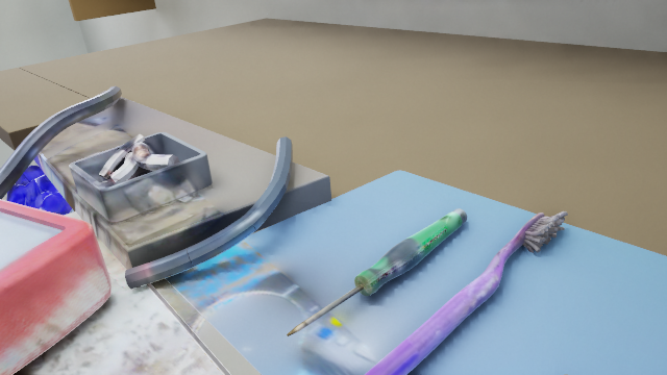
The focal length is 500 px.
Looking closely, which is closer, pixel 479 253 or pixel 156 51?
pixel 479 253

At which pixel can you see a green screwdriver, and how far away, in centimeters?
(368, 282), 24.0 centimeters

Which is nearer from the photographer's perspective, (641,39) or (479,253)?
(479,253)

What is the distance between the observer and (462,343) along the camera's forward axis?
8.55 inches

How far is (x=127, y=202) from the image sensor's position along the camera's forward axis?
0.968ft

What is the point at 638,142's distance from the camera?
39.3 centimetres

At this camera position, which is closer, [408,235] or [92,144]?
[408,235]

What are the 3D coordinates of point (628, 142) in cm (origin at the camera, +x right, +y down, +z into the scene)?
(23.4, -3.6, 39.5)

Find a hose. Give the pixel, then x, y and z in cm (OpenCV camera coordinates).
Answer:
[193, 254], at (-7.5, 3.6, 26.8)

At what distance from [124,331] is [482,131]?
32.6 centimetres

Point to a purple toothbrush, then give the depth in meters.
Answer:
(476, 289), 0.230 meters

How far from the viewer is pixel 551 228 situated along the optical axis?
27.4 cm

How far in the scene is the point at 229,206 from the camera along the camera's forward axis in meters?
0.304

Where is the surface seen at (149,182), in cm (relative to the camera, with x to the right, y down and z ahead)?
(-11.1, -0.3, 30.1)

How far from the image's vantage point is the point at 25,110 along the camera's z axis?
2.000ft

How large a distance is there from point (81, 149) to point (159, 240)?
0.187 metres

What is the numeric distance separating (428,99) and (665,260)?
312mm

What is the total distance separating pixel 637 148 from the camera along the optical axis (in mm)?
383

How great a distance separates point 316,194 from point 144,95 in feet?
1.303

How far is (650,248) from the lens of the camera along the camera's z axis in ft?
0.881
